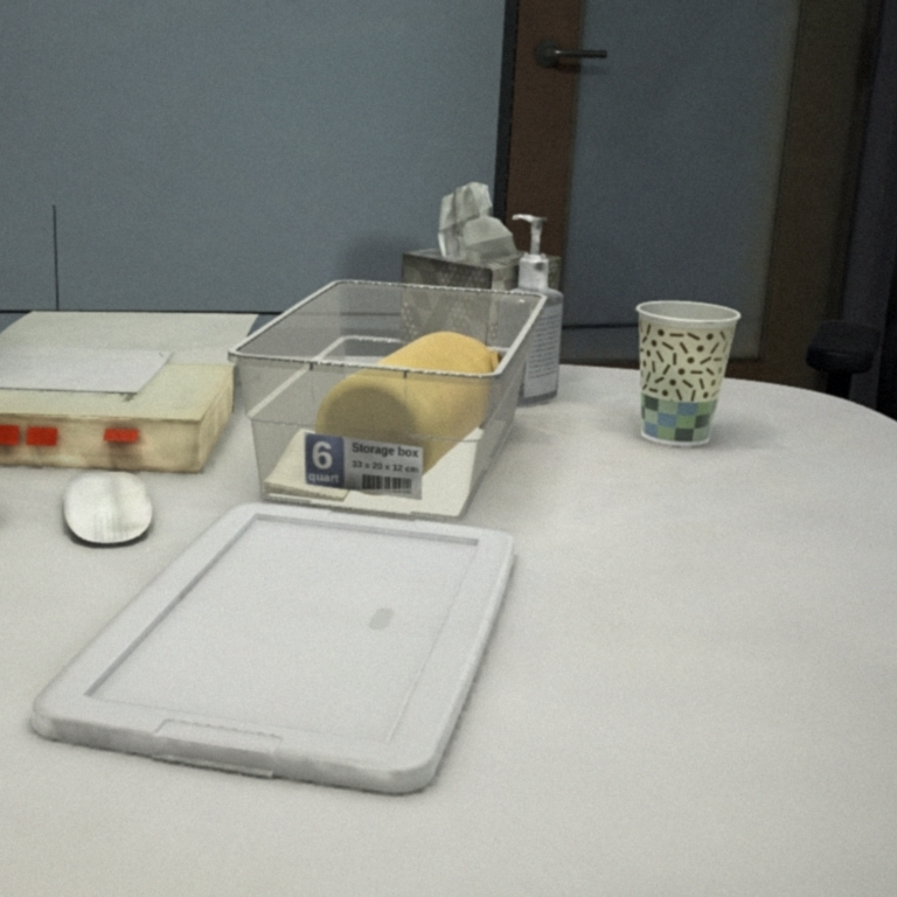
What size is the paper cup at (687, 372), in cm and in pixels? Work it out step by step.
Real span ≈ 13.4 cm
Edges: (687, 301), (687, 445)
Span in the image = 445 − 301 = 144 px
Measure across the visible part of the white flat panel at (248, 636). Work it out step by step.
Real span ≈ 20.9 cm
Edges: (110, 620), (478, 665)
Span in the image = √((478 − 110)² + (665 − 620)²) = 371 px
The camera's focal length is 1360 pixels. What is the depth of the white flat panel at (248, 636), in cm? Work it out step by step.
Depth = focal length × real span ÷ span in the image = 1360 × 20.9 ÷ 371 = 76.6 cm
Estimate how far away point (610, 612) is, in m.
0.835
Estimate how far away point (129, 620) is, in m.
0.775
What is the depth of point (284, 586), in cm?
83.8
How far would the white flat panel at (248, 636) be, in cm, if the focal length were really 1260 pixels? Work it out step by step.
Depth = focal length × real span ÷ span in the image = 1260 × 20.9 ÷ 371 = 71.0 cm
